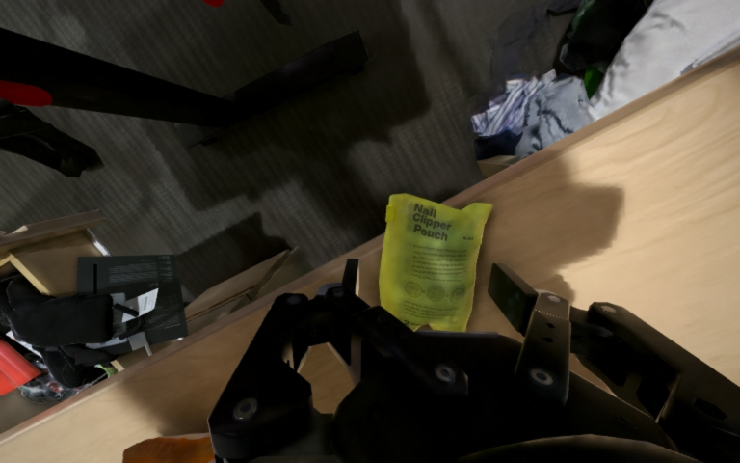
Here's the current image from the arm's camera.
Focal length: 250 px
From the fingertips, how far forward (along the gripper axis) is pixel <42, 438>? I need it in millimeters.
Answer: 12 millimeters
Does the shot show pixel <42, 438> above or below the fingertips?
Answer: Below
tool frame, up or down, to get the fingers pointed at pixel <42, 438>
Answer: Down
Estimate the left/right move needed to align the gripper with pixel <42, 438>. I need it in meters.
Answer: Left: 0.348 meters
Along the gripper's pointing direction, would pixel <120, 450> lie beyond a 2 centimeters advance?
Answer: Nope
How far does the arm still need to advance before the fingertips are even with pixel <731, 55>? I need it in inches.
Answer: 0.5 inches
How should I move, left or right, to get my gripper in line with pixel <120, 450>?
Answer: Left
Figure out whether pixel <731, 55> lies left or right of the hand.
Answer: Right
